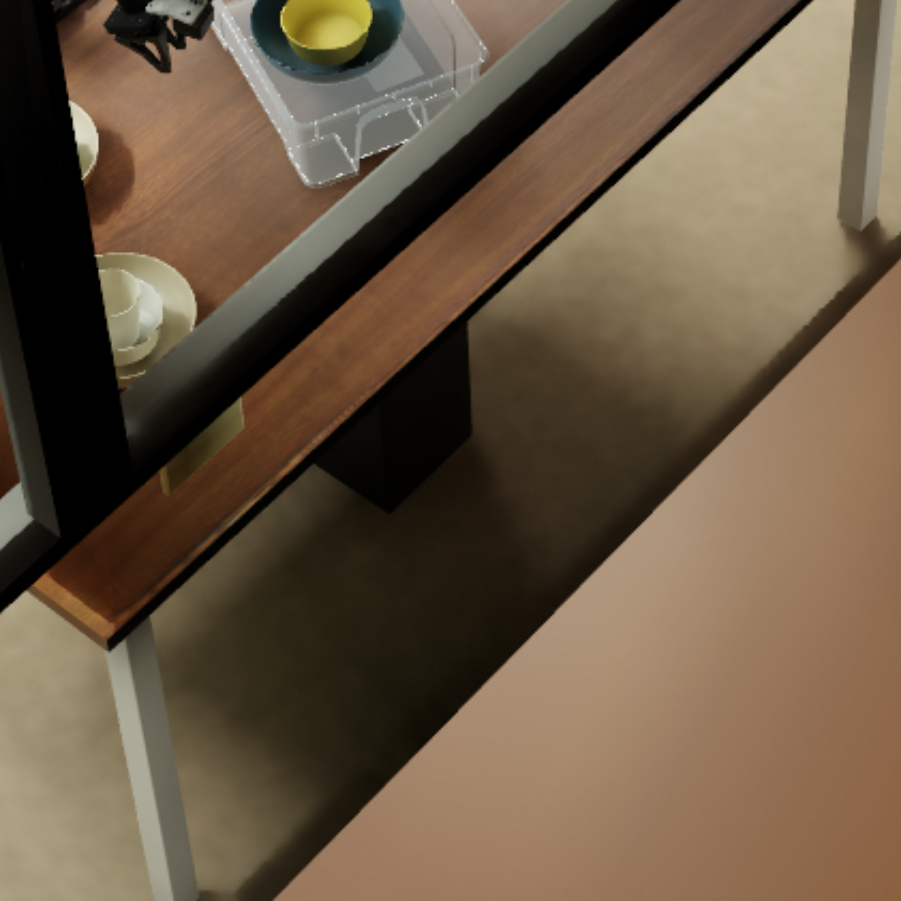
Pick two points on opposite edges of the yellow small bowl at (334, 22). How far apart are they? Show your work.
Actual size ≈ 11.4 cm
Edges: (283, 25), (369, 25)
Size in pixels = 369 - 283 = 86 px
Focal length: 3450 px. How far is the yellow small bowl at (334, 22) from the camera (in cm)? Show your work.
Depth = focal length · actual size / size in pixels = 3450 · 11.4 / 86 = 457.3 cm
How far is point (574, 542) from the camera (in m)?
4.921
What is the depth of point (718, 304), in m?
5.179
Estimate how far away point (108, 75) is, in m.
4.555
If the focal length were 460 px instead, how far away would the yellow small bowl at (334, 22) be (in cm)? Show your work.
Depth = focal length · actual size / size in pixels = 460 · 11.4 / 86 = 61.0 cm
